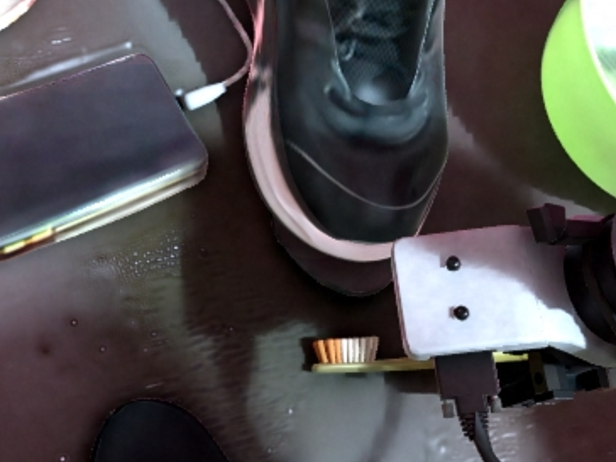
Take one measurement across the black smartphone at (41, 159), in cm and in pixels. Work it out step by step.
Physical size ~ 7.9 cm
Opposite edges: (20, 92), (67, 238)
Size in pixels = sqrt((67 - 20)**2 + (238 - 92)**2) = 153 px
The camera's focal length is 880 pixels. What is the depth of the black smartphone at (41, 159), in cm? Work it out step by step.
Depth = focal length * physical size / size in pixels = 880 * 7.9 / 153 = 45.4 cm
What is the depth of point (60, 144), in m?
0.438
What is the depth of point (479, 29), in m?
0.575
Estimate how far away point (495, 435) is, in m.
0.458
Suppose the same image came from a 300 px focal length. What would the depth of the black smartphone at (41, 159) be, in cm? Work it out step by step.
Depth = focal length * physical size / size in pixels = 300 * 7.9 / 153 = 15.5 cm
